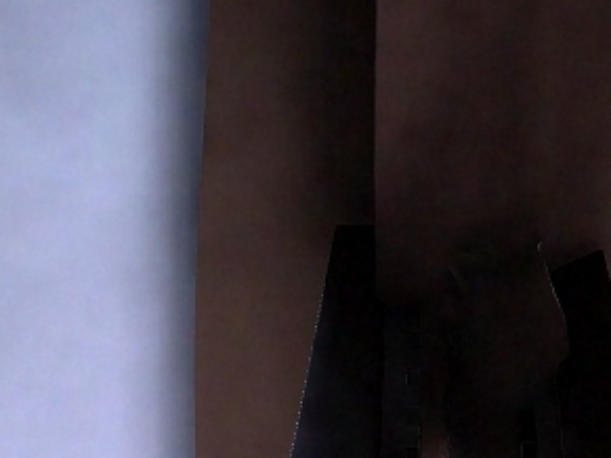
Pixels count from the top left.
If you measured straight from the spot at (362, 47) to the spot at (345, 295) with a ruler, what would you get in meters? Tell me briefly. About 0.022m, straight-line.
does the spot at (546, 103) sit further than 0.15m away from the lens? no
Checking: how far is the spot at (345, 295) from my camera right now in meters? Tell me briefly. Roughly 0.125m.
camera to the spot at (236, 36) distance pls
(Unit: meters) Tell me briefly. Estimated at 0.129m.
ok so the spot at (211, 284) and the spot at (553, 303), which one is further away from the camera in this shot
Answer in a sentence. The spot at (211, 284) lies farther out.
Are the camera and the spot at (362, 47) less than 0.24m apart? yes
